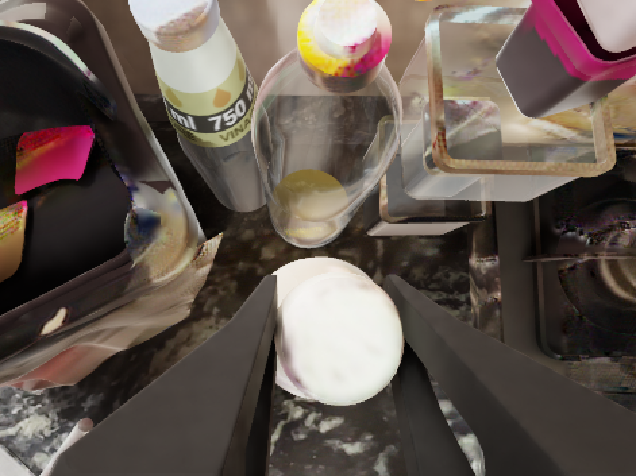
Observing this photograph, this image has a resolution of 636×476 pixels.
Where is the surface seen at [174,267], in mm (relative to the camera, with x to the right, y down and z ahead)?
(-66, 14, 192)

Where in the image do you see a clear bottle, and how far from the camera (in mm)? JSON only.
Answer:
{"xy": [320, 154], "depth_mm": 174}

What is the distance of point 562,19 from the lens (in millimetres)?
162

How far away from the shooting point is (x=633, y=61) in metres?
0.153

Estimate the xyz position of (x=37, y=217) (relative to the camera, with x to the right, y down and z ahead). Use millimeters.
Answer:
(-178, -13, 262)

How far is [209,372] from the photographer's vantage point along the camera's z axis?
0.065 meters

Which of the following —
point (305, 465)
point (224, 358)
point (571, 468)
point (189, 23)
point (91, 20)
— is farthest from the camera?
point (305, 465)

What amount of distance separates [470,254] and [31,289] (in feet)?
1.145

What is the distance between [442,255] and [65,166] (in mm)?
316

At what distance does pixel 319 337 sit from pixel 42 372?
23.2 centimetres

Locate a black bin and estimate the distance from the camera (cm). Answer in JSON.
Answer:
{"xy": [2, 86], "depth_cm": 18.3}

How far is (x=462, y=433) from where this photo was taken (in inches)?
15.15

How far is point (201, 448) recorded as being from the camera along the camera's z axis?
0.048 metres

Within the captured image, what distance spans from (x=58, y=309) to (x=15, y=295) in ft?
0.342

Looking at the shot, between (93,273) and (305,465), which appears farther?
(305,465)

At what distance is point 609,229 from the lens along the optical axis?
460mm

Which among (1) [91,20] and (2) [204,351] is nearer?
(2) [204,351]

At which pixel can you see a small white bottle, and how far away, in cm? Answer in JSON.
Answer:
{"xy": [332, 348], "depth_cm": 9.8}

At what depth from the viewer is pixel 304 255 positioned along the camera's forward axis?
39.8cm

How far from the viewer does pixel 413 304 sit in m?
0.096
